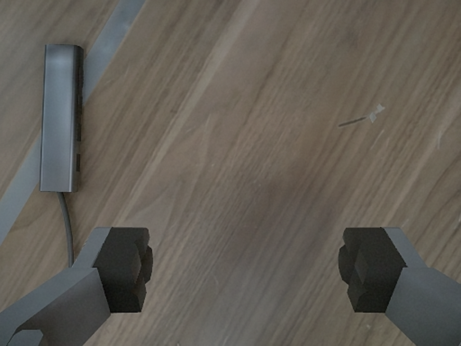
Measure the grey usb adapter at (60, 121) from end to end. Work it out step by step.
True size ≈ 11.1 cm
Opposite edges: (58, 191), (64, 44)
Size in the image = √((64 − 58)² + (191 − 44)²) = 147 px
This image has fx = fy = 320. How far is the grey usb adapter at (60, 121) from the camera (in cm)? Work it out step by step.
Depth = focal length × true size ÷ size in the image = 320 × 11.1 ÷ 147 = 24.2 cm
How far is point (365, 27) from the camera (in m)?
0.249
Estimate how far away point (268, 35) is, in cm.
25.0
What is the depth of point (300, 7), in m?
0.250
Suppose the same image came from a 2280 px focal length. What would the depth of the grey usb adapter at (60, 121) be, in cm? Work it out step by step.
Depth = focal length × true size ÷ size in the image = 2280 × 11.1 ÷ 147 = 172.2 cm
